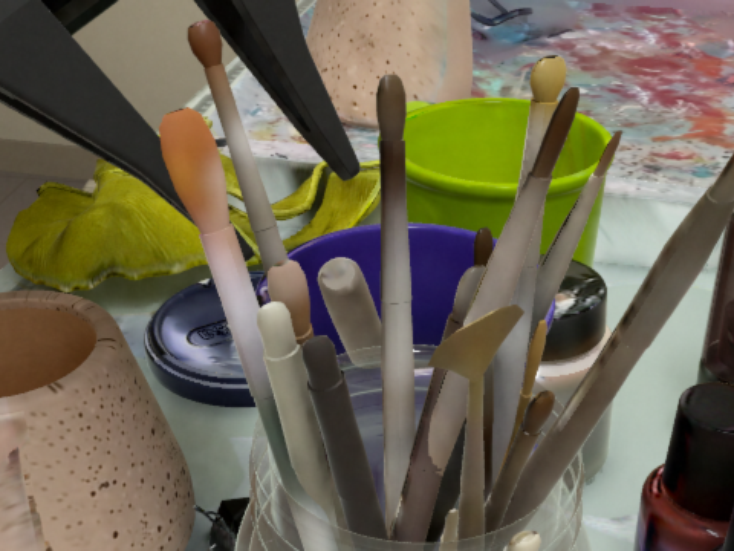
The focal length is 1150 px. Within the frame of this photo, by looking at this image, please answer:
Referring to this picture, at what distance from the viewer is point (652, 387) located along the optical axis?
44.8 centimetres

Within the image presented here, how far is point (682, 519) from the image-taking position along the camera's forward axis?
28.5 centimetres

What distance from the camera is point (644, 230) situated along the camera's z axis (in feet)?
1.72

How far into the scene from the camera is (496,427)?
218 mm

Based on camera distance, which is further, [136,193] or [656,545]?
[136,193]

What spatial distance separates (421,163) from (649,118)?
0.841 feet

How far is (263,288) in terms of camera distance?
329 millimetres

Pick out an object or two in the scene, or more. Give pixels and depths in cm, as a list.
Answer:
- paintbrush (587, 403): 17.9 cm

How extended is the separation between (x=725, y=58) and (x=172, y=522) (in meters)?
0.55

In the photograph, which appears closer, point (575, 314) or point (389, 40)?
point (575, 314)

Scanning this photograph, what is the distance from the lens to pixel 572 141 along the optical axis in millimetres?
456

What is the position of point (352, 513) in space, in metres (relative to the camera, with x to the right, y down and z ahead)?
(-0.003, 0.041, 0.199)

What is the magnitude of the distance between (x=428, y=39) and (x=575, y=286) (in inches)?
11.26

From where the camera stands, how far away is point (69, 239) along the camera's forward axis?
1.645 feet

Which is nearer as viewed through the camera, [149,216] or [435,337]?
[435,337]

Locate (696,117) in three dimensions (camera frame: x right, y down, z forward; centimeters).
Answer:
(19.4, -9.3, 67.2)

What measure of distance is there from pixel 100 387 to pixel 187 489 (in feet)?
0.18

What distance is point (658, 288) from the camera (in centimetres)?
15.9
